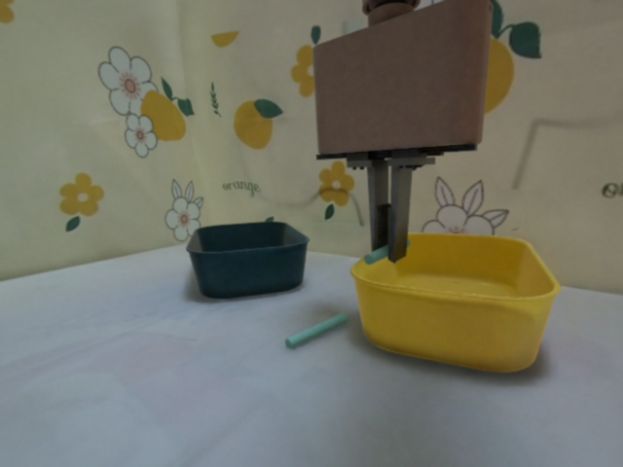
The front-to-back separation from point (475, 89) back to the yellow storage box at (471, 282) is 208 mm.
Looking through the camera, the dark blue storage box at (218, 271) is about 402 mm away.
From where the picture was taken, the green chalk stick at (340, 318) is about 332 mm away.
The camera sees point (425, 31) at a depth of 236 mm.
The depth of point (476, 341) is 243 mm.
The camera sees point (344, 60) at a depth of 283 mm.
